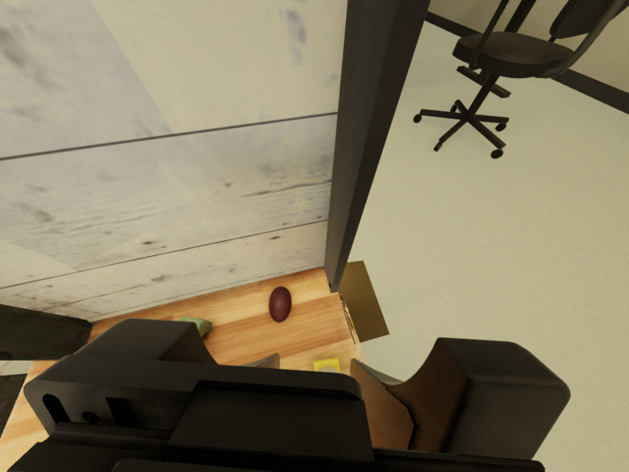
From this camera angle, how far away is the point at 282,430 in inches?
1.15

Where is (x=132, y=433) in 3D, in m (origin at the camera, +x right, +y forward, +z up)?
(-0.030, 0.033, -0.033)

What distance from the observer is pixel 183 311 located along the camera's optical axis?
0.905 ft

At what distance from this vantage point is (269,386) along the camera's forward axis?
34 mm

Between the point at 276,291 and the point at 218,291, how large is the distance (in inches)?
3.51

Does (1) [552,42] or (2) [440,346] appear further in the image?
(1) [552,42]

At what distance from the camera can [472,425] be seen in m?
0.04

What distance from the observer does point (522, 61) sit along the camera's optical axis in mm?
928

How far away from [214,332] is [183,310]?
0.06 meters

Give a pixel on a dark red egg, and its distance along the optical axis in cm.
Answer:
(277,294), 27.3 cm

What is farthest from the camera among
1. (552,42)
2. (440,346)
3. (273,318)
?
(552,42)

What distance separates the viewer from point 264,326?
26.5 centimetres

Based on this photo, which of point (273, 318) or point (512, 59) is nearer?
point (273, 318)

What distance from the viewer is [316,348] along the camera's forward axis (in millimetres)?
251

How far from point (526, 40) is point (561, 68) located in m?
0.34

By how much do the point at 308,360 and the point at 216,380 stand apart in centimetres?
24.6

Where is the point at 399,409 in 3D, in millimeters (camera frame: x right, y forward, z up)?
(27, 63, -56)

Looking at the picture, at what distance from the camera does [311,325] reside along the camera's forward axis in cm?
26.5
